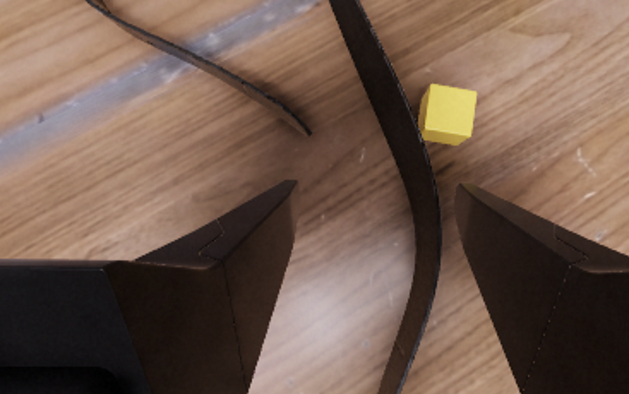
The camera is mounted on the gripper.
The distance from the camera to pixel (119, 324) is 4.2 centimetres.
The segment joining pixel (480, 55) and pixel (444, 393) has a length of 19.7 centimetres.
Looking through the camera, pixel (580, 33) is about 17.7 centimetres away.
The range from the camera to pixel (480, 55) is 18.5 centimetres.
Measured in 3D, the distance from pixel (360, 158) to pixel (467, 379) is 13.6 centimetres.
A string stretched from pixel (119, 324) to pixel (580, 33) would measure 26.1 centimetres.
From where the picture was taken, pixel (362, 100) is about 19.4 centimetres away.
